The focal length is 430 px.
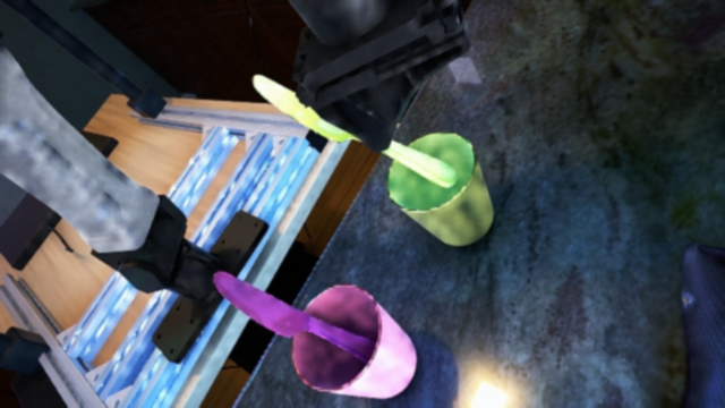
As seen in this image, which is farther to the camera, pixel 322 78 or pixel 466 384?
pixel 466 384

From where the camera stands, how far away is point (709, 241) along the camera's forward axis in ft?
0.966

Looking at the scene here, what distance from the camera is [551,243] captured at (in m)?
0.350

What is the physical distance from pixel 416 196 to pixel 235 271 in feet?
0.884

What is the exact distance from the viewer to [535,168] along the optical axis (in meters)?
0.393

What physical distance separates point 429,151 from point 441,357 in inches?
6.77

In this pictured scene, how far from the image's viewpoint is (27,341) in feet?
2.158

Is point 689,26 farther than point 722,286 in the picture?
Yes

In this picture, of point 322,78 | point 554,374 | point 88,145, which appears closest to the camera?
point 322,78

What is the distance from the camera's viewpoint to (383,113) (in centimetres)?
28.9

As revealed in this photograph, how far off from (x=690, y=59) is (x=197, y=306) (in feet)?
1.877

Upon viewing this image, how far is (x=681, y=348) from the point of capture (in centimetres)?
27.3

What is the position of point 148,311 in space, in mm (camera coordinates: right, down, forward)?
(-295, 148, 596)

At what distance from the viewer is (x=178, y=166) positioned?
849 millimetres

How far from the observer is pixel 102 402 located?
547mm

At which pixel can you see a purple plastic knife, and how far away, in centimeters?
[296, 319], 32.8 centimeters

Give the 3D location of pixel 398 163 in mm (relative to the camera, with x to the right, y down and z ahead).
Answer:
(31, -35, 370)

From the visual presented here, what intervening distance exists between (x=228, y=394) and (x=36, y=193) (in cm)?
147.3
